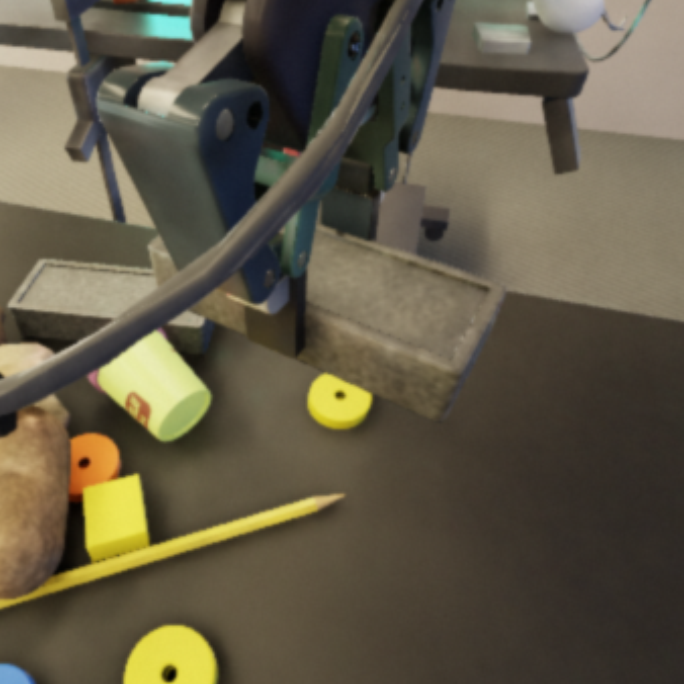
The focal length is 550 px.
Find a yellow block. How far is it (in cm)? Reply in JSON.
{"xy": [114, 498], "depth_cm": 26.7}
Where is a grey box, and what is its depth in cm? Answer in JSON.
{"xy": [359, 336], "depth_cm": 17.7}
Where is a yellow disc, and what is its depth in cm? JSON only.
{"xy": [146, 676], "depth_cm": 22.0}
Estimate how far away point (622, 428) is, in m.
0.312
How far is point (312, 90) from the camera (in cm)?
13.5
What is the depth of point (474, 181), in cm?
188.6
